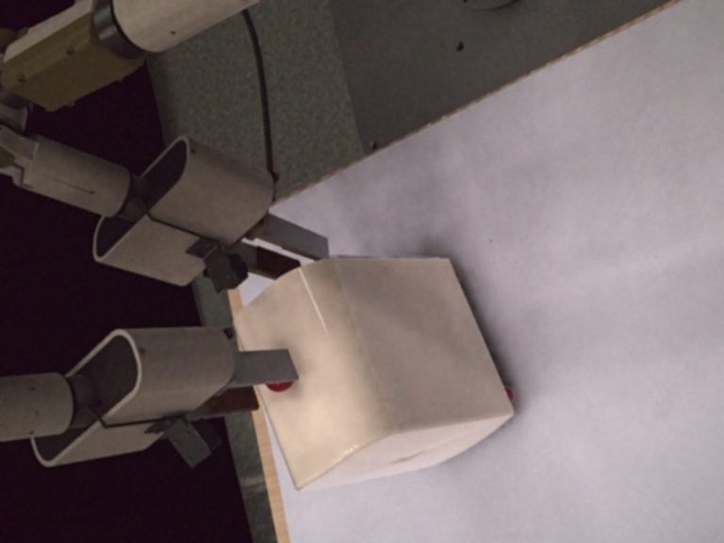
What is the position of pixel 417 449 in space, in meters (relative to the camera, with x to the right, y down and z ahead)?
(0.047, 0.150, 1.011)

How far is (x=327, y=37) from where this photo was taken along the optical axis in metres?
2.157

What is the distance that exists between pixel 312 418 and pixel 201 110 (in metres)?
1.544

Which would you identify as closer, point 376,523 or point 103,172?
point 103,172

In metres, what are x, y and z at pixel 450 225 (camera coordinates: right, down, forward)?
(0.083, -0.043, 1.131)

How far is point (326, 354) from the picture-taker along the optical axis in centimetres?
95.9

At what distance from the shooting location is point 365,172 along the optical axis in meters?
1.208

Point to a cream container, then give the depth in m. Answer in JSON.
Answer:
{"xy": [398, 405], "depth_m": 0.958}

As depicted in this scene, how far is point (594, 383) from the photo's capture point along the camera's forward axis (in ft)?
3.356

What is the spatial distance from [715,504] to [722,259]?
19.4cm

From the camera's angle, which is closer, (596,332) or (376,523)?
(596,332)

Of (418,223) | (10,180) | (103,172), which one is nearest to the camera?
(103,172)

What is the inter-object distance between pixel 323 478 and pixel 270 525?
53.50 inches

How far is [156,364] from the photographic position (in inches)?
31.54

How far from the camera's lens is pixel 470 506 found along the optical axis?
1.119 meters

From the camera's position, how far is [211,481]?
2.306 metres

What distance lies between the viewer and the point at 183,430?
0.878m

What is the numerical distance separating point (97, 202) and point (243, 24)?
4.717 ft
